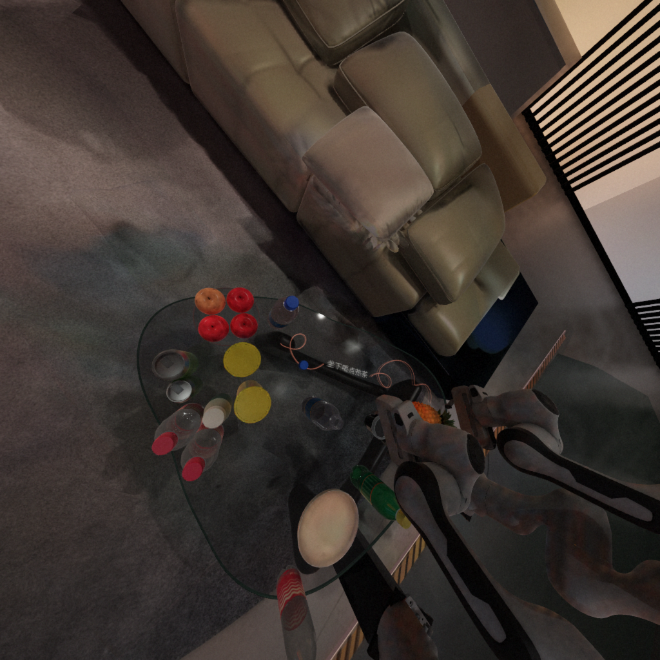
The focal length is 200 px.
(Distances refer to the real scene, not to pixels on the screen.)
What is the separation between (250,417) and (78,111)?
1450 millimetres

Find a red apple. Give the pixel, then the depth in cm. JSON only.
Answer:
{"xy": [234, 301], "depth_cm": 54.4}

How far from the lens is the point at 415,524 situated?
0.38 m

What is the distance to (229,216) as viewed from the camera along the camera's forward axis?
1.01m

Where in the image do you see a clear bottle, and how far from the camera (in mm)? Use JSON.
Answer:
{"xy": [290, 578], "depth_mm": 523}

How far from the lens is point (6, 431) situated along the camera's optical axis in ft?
2.13

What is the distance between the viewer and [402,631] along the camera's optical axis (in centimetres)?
60.0

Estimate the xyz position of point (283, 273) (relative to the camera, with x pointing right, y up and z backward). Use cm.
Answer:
(-24.7, 29.8, -107.3)

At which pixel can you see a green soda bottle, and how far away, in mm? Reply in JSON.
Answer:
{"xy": [384, 503], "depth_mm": 513}

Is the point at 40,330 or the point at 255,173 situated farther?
the point at 255,173

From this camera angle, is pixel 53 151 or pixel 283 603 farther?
pixel 53 151

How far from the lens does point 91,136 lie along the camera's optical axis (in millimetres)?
840

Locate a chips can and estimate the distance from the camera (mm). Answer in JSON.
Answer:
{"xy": [235, 364], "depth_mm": 409}

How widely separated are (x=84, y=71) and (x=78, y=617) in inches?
80.38

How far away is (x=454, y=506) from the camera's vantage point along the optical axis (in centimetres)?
40.1

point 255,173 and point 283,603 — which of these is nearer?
point 283,603

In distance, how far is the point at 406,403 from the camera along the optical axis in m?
0.56

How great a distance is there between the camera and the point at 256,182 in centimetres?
108.8

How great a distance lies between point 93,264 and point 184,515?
1.03 m

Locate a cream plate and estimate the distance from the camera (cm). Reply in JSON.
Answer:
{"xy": [320, 528], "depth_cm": 60.9}

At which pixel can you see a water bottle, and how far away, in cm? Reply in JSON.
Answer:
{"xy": [170, 430], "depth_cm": 35.3}

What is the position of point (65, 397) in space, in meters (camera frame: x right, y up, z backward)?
(-0.921, -0.237, -0.708)

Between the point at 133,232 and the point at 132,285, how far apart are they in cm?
22.8
